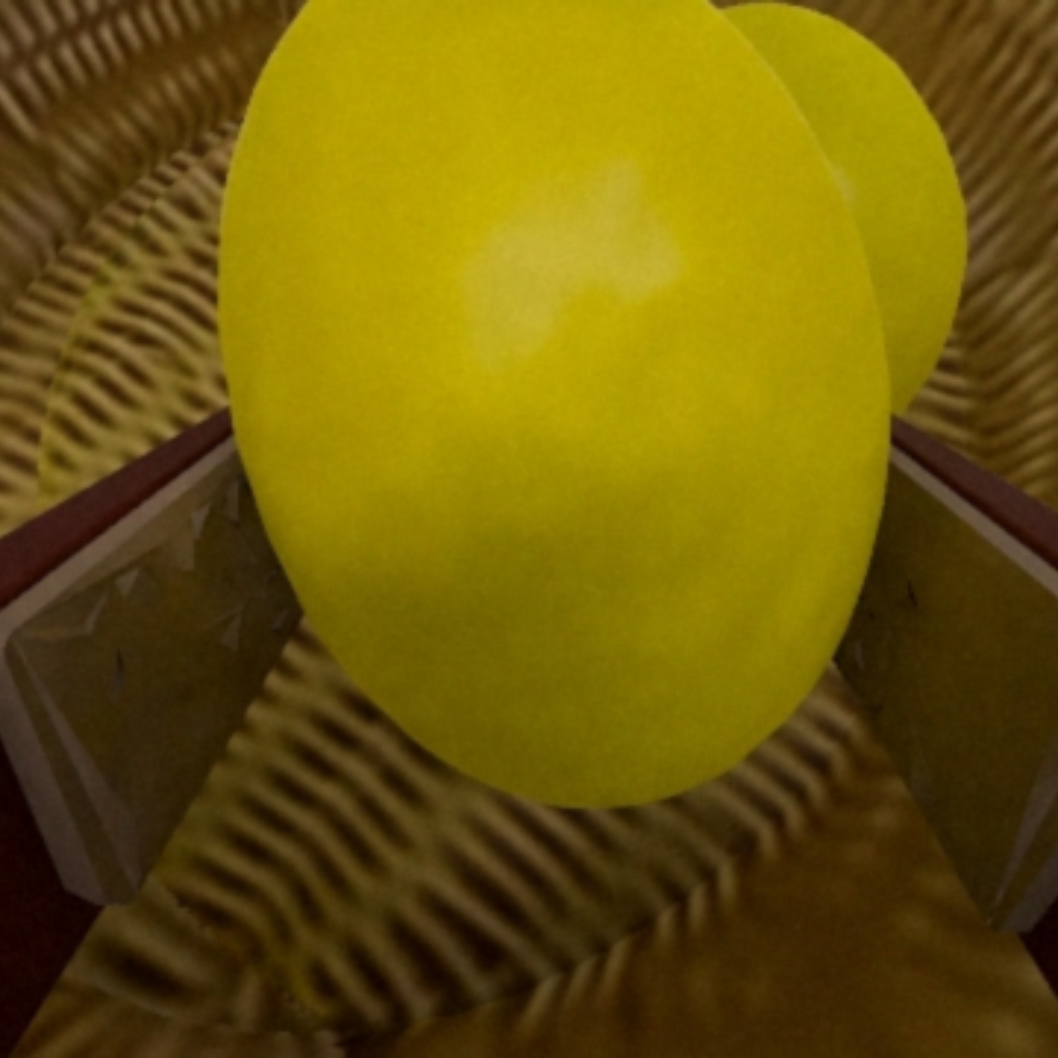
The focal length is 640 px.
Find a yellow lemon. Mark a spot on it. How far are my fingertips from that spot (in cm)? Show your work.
Where the fingertips would meet: at (559, 511), depth ≈ 7.1 cm
Yellow lemon: at (527, 339), depth ≈ 3.5 cm
Ahead = object depth - fingertip depth = 3.5 - 7.1 = -3.6 cm
Right of the fingertips ≈ -0.3 cm
Down from the fingertips ≈ -0.9 cm
Total distance = √(ahead² + right² + down²) = √((-3.6)² + (-0.3)² + (-0.9)²) = 3.7 cm
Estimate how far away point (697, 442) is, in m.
0.038
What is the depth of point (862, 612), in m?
0.059
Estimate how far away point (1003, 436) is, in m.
0.126
